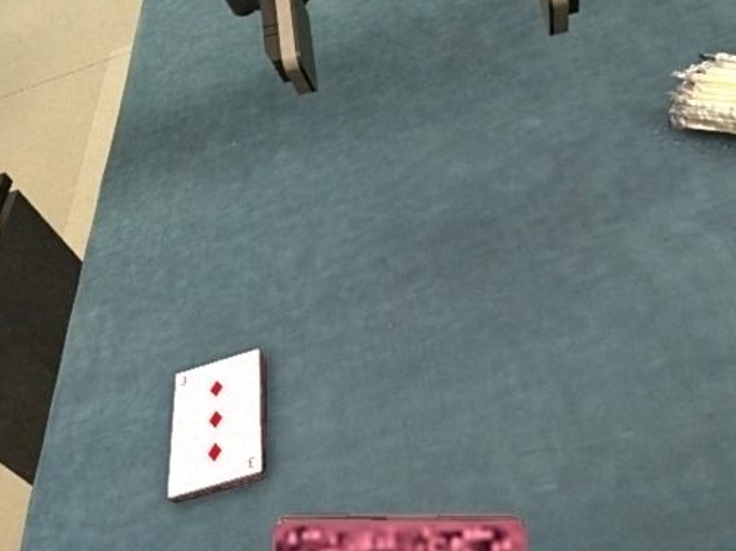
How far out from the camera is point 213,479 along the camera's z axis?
46.2cm

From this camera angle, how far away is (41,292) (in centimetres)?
75.5

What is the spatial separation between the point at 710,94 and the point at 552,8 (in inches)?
11.32

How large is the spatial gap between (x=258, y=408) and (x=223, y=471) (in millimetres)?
43

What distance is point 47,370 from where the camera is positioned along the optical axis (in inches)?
28.98

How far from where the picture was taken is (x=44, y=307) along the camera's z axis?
0.754 m

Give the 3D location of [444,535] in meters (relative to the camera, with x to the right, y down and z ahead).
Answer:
(0.018, 0.061, 0.187)

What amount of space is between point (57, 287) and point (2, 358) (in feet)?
0.295

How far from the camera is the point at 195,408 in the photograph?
19.75 inches

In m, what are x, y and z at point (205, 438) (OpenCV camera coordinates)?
(-0.097, 0.098, 0.483)

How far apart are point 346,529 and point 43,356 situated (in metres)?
0.617

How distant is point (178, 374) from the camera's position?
1.724 ft

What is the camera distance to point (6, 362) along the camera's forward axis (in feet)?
2.381

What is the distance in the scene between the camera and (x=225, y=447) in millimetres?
474

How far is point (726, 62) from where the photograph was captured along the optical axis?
1.715ft

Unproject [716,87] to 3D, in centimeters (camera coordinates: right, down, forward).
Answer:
(22.3, -12.0, 50.5)
